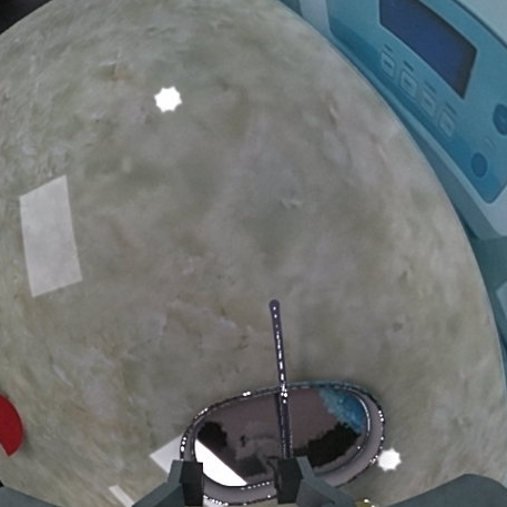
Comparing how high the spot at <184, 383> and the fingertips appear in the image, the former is higher.
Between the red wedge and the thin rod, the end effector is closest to the thin rod.
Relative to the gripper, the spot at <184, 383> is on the left.
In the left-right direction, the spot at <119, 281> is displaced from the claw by 0.100 m to the left.
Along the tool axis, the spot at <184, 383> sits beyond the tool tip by 0.118 m.
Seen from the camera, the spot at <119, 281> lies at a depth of 0.235 m.
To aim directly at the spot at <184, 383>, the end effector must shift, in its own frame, down.
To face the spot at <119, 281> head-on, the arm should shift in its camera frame up.
